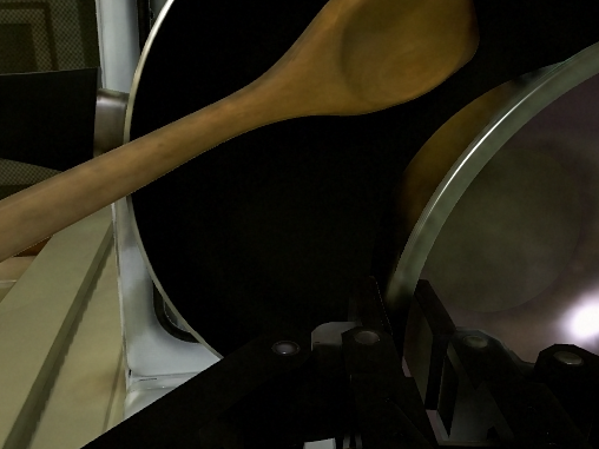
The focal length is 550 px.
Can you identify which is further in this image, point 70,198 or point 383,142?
point 383,142

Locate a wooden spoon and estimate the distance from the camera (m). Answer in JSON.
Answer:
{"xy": [369, 22], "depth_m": 0.273}

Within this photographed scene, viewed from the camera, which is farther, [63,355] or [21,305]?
[21,305]

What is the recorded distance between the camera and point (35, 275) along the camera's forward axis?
73.5cm

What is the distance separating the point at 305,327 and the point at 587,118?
7.20 inches

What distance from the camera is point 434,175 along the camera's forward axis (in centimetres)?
16.3

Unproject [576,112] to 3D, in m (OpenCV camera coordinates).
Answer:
(0.113, -0.046, 0.227)

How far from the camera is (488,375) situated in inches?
4.36

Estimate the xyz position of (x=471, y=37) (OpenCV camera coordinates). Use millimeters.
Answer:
(91, -99, 296)

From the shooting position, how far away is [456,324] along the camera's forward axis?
257 millimetres

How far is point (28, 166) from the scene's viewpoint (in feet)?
3.806

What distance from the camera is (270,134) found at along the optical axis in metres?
0.296

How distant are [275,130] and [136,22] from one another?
0.095 metres

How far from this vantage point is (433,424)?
8.30 inches

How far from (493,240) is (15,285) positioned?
0.641m

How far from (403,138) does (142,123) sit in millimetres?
144

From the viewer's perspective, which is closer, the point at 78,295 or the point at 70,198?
the point at 70,198

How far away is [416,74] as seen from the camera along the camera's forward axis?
0.291m
